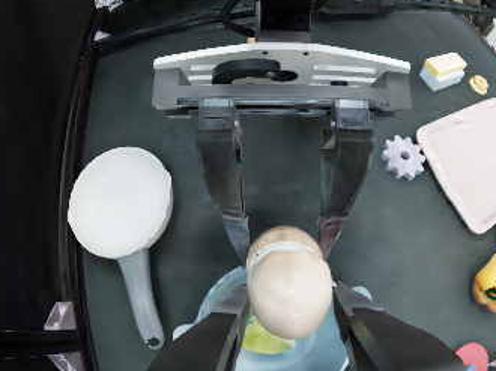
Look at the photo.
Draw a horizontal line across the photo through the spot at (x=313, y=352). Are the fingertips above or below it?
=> Above
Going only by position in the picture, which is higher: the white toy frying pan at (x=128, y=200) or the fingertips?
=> The white toy frying pan at (x=128, y=200)
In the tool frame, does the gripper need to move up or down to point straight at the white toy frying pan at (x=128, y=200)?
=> Down
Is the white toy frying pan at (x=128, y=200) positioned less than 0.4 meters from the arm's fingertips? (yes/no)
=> Yes
